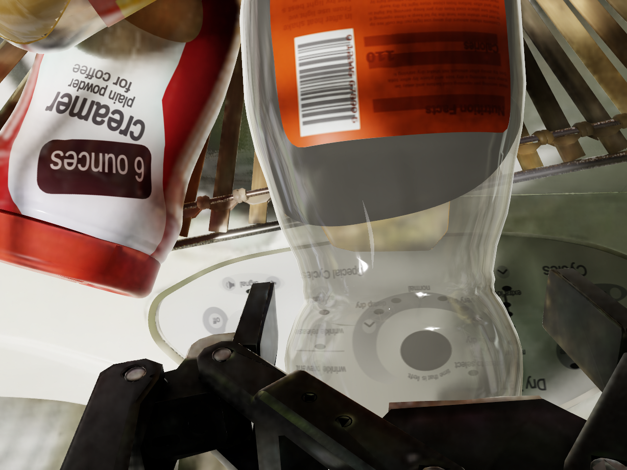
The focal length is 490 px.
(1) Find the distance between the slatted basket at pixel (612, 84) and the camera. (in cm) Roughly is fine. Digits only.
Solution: 20
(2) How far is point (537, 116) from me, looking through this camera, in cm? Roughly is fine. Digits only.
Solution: 30
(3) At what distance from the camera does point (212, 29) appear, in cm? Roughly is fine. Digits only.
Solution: 18
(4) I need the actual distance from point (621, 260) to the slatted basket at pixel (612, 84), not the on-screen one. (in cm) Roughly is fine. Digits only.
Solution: 19
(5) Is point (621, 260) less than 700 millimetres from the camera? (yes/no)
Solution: Yes
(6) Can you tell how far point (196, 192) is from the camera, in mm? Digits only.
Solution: 218
